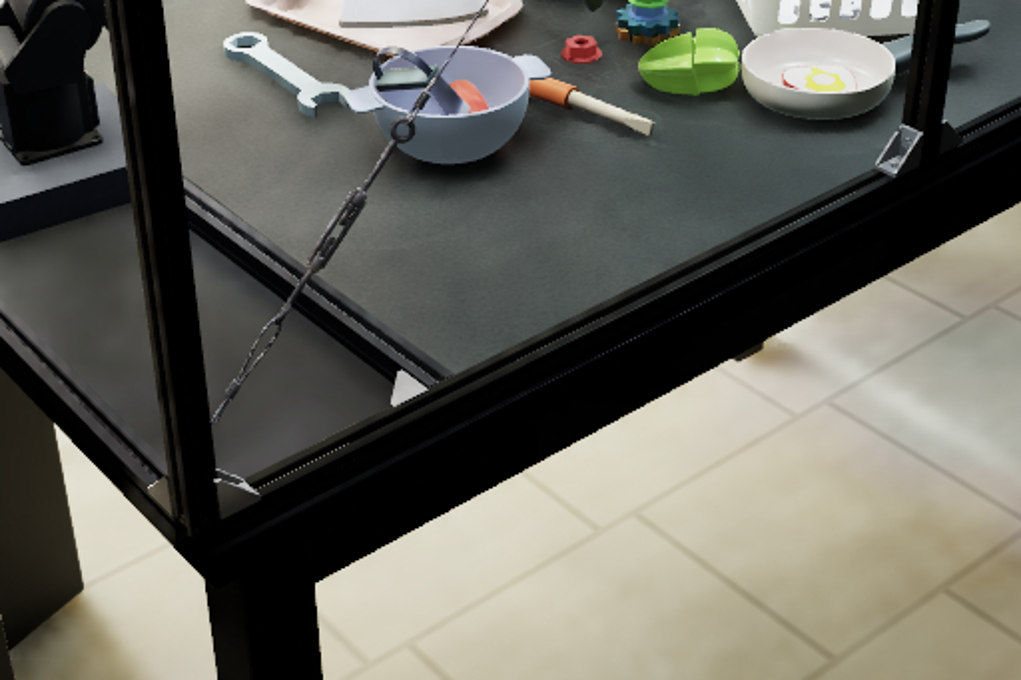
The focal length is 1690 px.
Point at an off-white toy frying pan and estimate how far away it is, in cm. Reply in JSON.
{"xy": [786, 44], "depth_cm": 137.7}
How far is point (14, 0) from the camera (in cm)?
122.1
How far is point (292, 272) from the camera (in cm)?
113.6
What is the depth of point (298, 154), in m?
1.302
